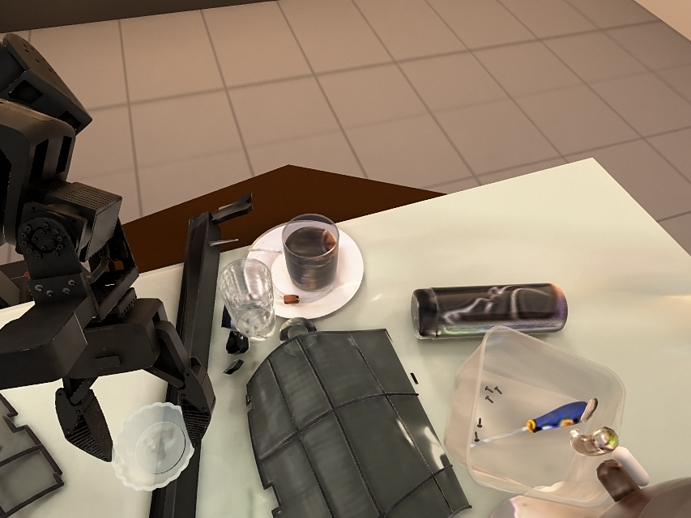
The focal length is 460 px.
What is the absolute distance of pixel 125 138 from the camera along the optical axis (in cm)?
205.0

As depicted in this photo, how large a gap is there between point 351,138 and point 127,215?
98.9cm

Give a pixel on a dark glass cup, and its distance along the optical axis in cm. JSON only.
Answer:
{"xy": [313, 255], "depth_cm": 68.1}

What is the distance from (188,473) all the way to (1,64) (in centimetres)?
51.1

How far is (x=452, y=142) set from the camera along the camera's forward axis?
210.3cm

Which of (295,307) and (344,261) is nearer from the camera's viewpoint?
(295,307)

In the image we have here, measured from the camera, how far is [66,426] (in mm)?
450

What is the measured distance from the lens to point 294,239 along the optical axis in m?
0.698

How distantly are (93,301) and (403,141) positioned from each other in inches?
74.02

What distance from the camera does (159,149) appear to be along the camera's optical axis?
201.7 cm

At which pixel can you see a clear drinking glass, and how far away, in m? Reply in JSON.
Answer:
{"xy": [248, 292], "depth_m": 0.659}

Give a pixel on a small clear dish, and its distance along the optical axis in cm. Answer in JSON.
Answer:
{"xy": [149, 455], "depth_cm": 49.5}

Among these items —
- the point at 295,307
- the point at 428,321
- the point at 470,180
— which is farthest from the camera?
the point at 470,180

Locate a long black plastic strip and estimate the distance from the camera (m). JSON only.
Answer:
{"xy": [189, 318], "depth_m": 0.653}

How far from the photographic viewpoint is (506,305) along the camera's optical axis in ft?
2.090

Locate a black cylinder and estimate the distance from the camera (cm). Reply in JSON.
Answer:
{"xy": [499, 300], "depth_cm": 63.9}

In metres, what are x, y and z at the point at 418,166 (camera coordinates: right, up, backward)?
(0.318, 0.404, -2.005)

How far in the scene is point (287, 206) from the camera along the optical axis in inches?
46.83

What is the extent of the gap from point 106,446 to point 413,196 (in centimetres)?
93.2

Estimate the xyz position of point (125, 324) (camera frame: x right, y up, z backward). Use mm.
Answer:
(-189, -57, -405)

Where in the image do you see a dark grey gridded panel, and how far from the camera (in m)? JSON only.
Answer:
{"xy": [356, 445], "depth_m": 0.558}

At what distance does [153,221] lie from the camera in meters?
1.150

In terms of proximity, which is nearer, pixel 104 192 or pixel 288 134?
pixel 104 192
